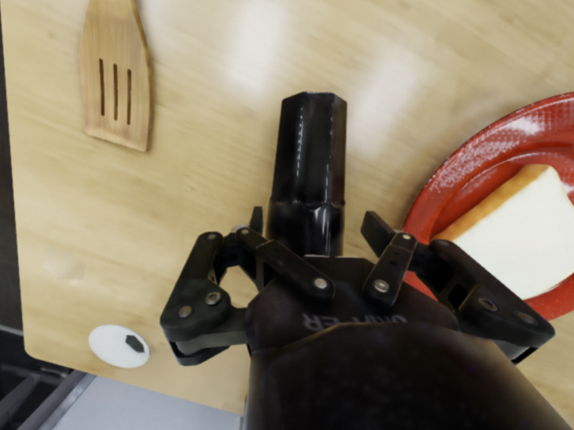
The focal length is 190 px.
* **the wooden spatula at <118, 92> left or right of hand:** Left
* **closer_to_gripper the surface at <381, 191> or the surface at <145, 159>:** The surface at <381, 191>
* **L/R of the surface at <138, 269> w.r.t. gripper:** Left
* **the wooden spatula depth value:** 169 mm
* **required vertical TCP shift to the wooden spatula, wrist frame:** Up: 93 mm
